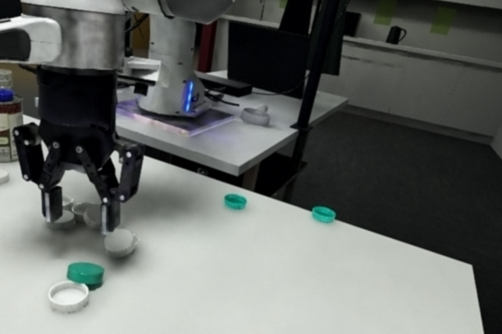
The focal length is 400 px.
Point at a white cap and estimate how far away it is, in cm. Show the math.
Pixel: (64, 297)
Edge pixels: (49, 296), (87, 296)
Size in the image = 87 - 49 = 38 px
Real size ≈ 4.2 cm
Depth = focal length × real size / size in the image = 400 × 4.2 / 38 = 44.2 cm
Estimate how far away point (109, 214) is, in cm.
42.9
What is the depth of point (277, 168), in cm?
172.2
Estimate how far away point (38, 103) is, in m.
0.379
